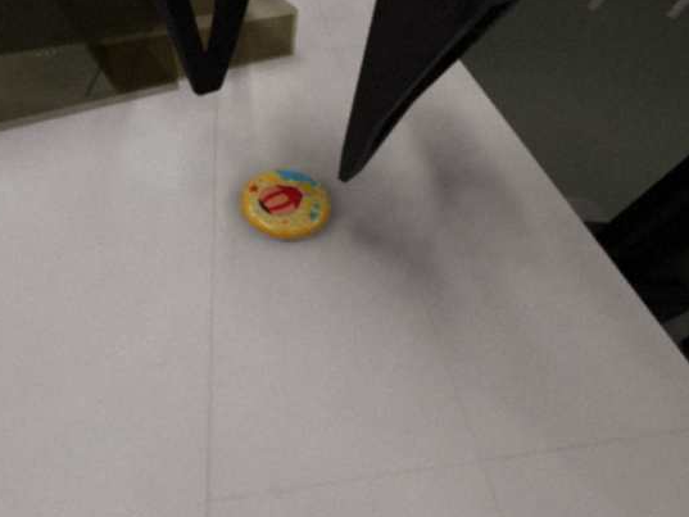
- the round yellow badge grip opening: 0.043 m
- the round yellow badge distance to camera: 0.176 m
